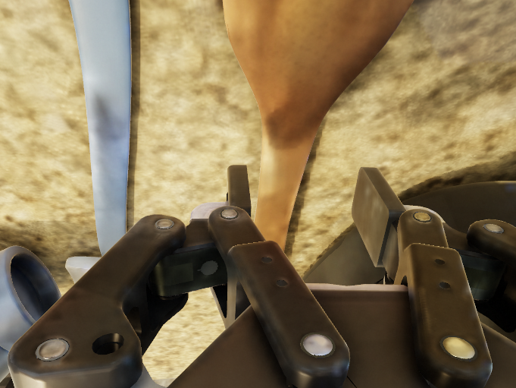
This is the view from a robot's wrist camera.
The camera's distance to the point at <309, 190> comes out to twenty-three centimetres.
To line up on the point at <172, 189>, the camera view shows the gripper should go down.
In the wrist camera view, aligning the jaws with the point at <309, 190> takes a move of one centimetre to the right and three centimetres down.
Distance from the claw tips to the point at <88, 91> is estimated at nine centimetres.
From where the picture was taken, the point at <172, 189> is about twenty-two centimetres away.
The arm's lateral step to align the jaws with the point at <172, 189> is six centimetres to the left.
